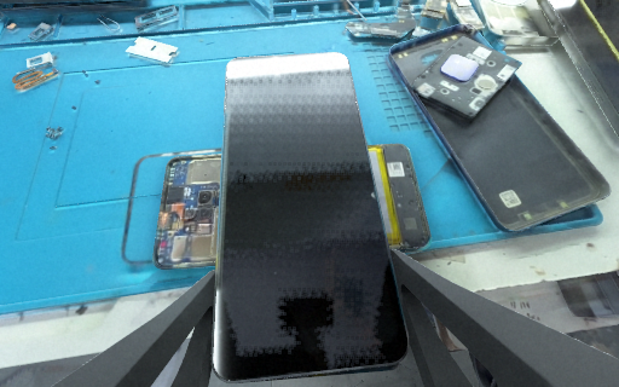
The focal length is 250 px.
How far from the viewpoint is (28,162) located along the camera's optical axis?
180mm

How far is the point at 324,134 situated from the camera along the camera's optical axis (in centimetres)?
13.4

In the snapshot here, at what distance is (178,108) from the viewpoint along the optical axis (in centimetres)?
19.9

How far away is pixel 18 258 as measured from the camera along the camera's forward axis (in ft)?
0.509

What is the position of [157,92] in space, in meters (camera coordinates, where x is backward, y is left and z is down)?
(-0.204, 0.123, -0.082)

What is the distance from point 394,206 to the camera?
15.9 cm

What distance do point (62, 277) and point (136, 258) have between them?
43mm

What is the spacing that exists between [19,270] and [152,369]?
16.3 cm

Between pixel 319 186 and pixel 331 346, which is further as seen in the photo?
pixel 319 186

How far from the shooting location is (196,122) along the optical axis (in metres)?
0.194

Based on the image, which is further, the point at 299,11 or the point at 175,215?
the point at 299,11

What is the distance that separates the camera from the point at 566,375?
44 mm

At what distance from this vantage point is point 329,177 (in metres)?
0.124

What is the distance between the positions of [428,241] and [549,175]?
0.343 ft

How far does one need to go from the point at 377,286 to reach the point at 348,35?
223mm

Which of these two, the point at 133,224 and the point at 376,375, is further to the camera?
the point at 376,375

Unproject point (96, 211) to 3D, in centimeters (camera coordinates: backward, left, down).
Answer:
(-16.7, 14.1, 1.2)
